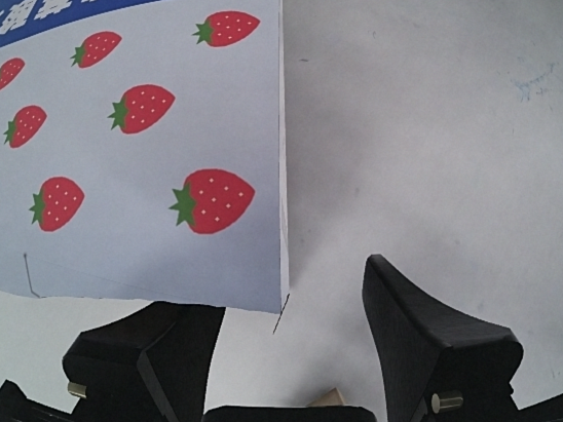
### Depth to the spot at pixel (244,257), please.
7.5 cm.

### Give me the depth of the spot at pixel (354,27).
24.0 cm.

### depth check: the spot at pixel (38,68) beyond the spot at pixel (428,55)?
No.

